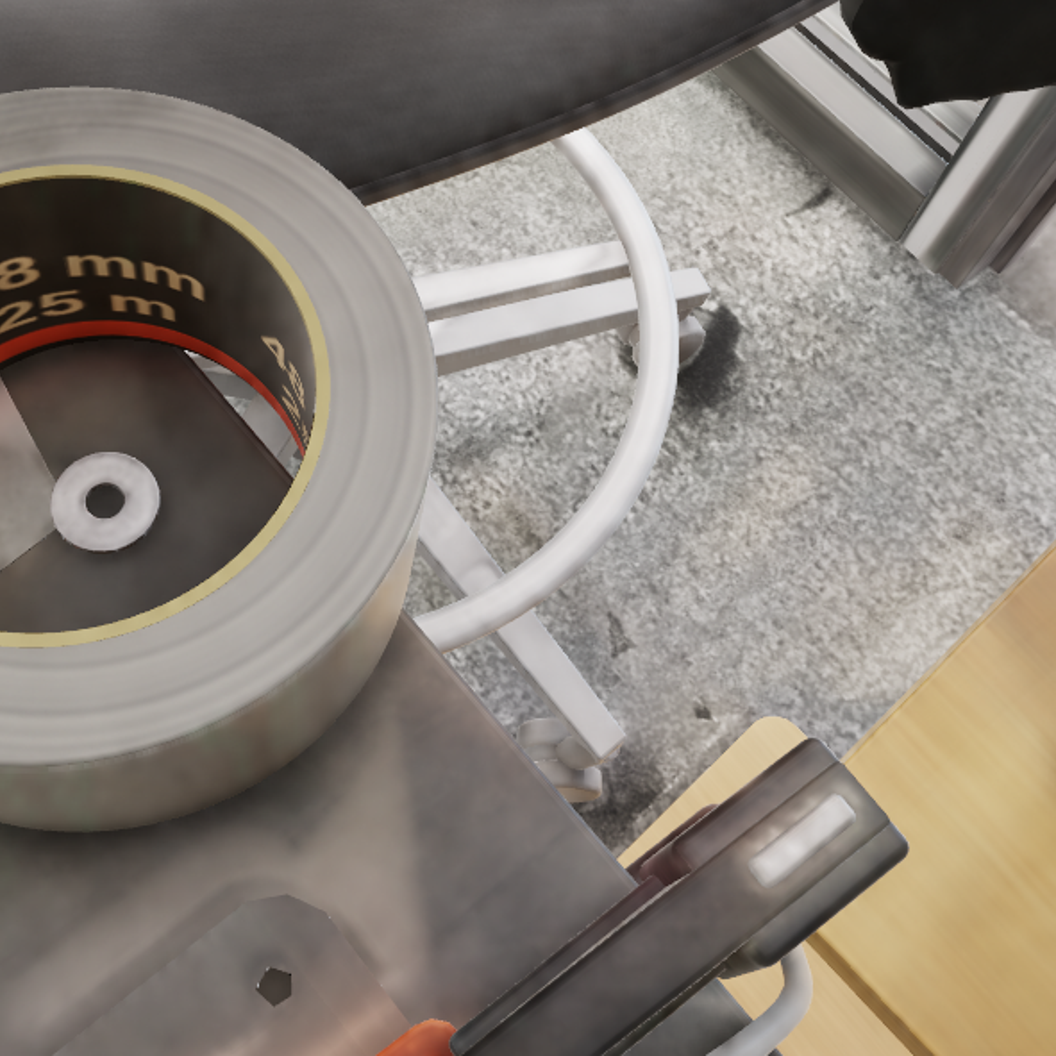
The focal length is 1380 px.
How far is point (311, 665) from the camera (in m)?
0.188
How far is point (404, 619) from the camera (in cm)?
24.3
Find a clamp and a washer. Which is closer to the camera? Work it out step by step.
Clamp: pixel (699, 885), depth ≈ 18.2 cm
Washer: pixel (88, 477), depth ≈ 24.9 cm
Compare the depths: 18.2 < 24.9
Closer: clamp
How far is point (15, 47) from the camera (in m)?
0.402
